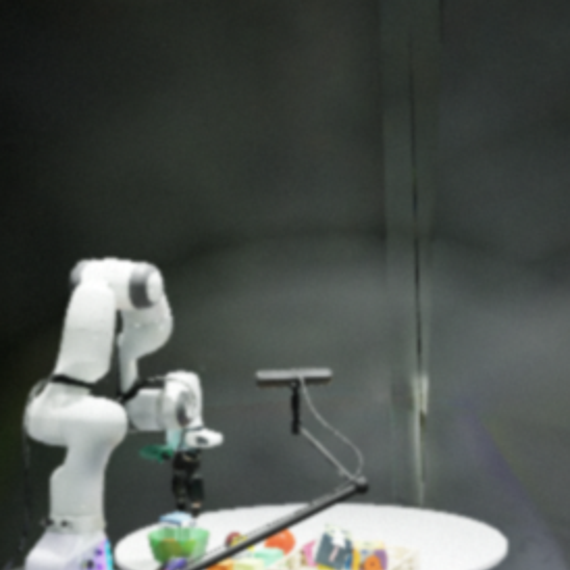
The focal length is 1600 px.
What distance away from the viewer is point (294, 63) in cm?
477.8

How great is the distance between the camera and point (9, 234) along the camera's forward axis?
202.72 inches

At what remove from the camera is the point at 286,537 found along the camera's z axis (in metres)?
3.989

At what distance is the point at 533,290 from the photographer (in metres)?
4.547

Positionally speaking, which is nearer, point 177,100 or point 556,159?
point 556,159

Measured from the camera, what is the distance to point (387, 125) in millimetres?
4672

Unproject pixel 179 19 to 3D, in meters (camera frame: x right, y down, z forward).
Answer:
(-0.325, -0.819, 4.898)

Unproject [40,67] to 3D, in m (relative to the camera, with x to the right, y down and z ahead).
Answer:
(-0.781, -0.694, 5.074)

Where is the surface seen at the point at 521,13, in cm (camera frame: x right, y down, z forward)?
(67.4, -77.3, 450.3)

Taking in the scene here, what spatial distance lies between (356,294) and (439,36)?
802 millimetres

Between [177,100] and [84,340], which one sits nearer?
[84,340]

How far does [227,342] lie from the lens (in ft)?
16.114

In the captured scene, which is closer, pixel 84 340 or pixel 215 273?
pixel 84 340

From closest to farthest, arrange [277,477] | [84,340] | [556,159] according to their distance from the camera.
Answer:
1. [84,340]
2. [556,159]
3. [277,477]

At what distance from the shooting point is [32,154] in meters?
5.103

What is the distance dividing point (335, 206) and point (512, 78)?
0.659m

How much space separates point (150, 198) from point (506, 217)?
3.715 feet

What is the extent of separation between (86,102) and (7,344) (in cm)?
82.2

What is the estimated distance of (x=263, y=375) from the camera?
343.0 centimetres

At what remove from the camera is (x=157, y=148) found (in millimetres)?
4952

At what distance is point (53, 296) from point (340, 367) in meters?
0.979

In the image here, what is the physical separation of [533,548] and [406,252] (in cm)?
91.5

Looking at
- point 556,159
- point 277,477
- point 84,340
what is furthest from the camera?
point 277,477
